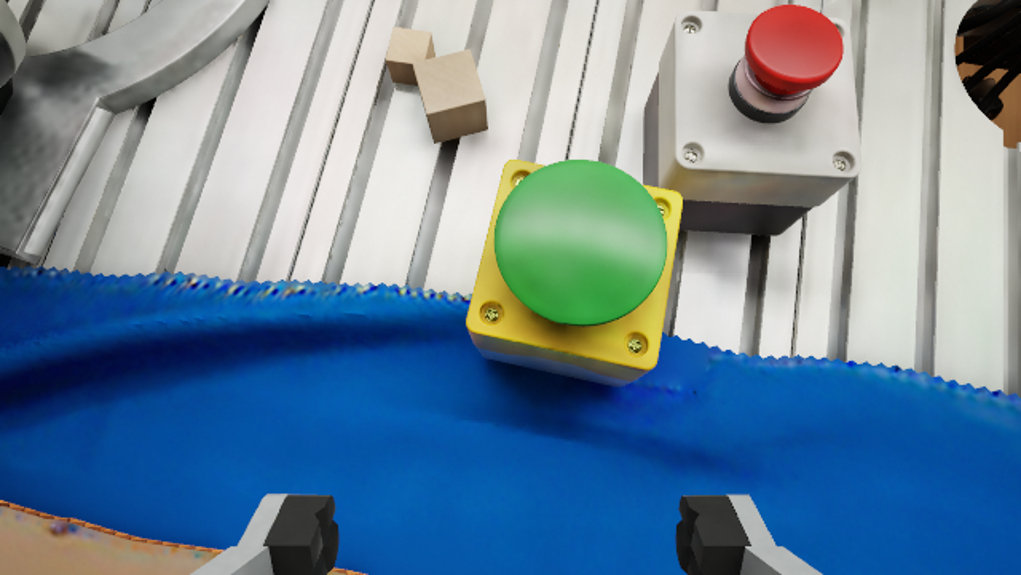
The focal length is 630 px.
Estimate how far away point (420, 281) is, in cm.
31.2
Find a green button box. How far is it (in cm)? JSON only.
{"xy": [547, 257], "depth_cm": 21.0}
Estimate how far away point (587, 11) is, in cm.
34.1
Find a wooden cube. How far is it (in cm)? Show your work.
Position in the image: (453, 93)
Edges: (442, 56), (463, 135)
Apparent size = √((463 − 442)² + (135 − 56)²) = 82 px
Actual size ≈ 3.9 cm
Depth = focal length × actual size ÷ apparent size = 630 × 3.9 ÷ 82 = 30.0 cm
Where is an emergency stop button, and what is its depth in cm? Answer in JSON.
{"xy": [769, 115], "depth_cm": 24.1}
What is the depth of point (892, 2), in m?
0.342
